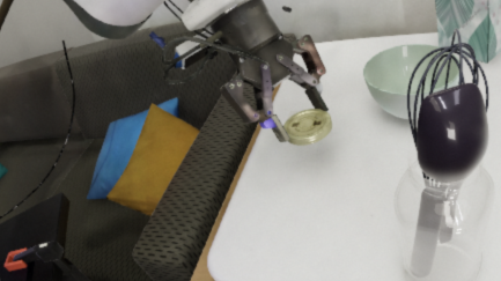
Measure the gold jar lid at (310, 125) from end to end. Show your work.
Real size ≈ 5.8 cm
Endpoints: (288, 133), (330, 119)
Apparent size = √((330 − 288)² + (133 − 119)²) = 44 px
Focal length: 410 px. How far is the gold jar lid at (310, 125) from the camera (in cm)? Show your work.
Distance = focal length × real size / apparent size = 410 × 5.8 / 44 = 54.0 cm
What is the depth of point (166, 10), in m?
1.125
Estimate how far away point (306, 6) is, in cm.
104.0
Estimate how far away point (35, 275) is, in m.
0.457
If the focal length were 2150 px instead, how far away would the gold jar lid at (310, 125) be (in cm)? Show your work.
Distance = focal length × real size / apparent size = 2150 × 5.8 / 44 = 283.4 cm
